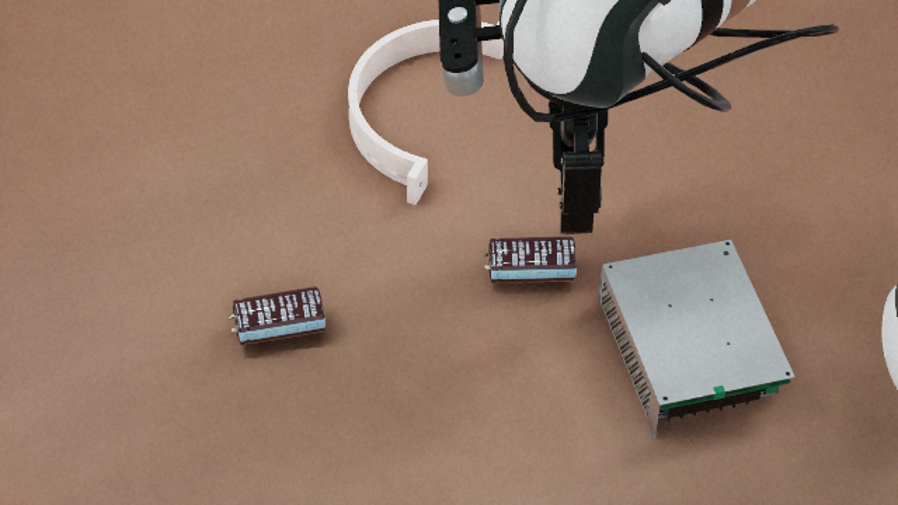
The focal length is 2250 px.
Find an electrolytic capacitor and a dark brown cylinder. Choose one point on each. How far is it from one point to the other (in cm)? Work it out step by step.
Electrolytic capacitor: at (275, 320), depth ~ 156.5 cm
Dark brown cylinder: at (540, 257), depth ~ 160.4 cm
Difference in the image plane ~ 19.1 cm
Depth difference = 160.4 - 156.5 = 3.9 cm
Straight-line distance = sqrt(difference in the image plane**2 + depth difference**2) = sqrt(19.1**2 + 3.9**2) = 19.5 cm
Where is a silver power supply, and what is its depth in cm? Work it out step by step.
Location: (730, 347)
Opposite edges: (621, 355), (758, 301)
Size in pixels = sqrt((758 - 621)**2 + (355 - 301)**2) = 147 px
Real size ~ 10.2 cm
Distance = focal length * real size / size in pixels = 2250 * 10.2 / 147 = 156.1 cm
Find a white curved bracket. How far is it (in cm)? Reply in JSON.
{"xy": [393, 49], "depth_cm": 176.1}
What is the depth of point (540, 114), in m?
1.283
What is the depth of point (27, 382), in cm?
156.0
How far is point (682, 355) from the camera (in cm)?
153.4
